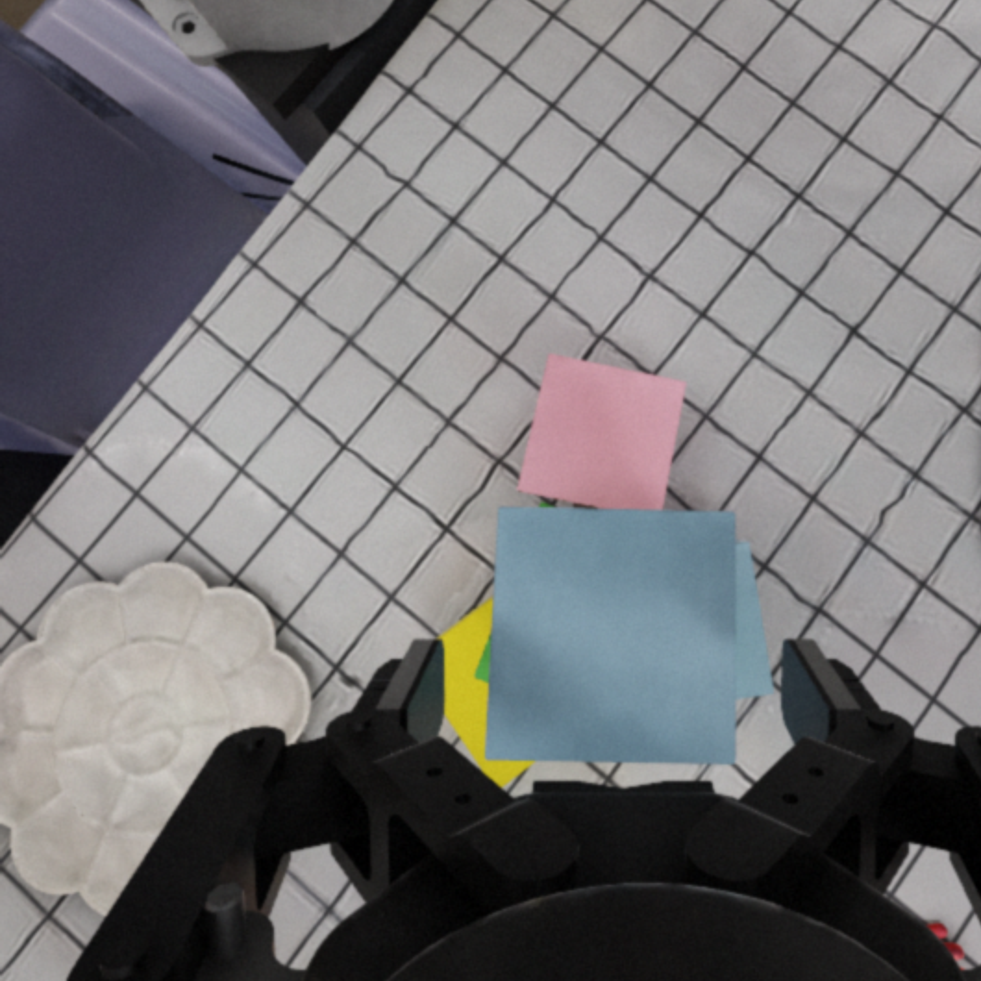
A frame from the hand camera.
(1) Current distance from fingertips to the pink cube at (580, 430), in cm?
Solution: 17.6 cm
(2) Where is the point at (739, 704) relative to my fingertips, in my own frame, in cm?
Solution: Right: 7.5 cm, down: 12.1 cm, forward: 20.4 cm
(3) Relative to the gripper, how far over to the left or right is the point at (169, 354), in cm?
Solution: Left: 25.4 cm
(4) From the gripper's perspective, how far above or below its aim is the point at (274, 354), in cm?
Solution: Up: 6.8 cm
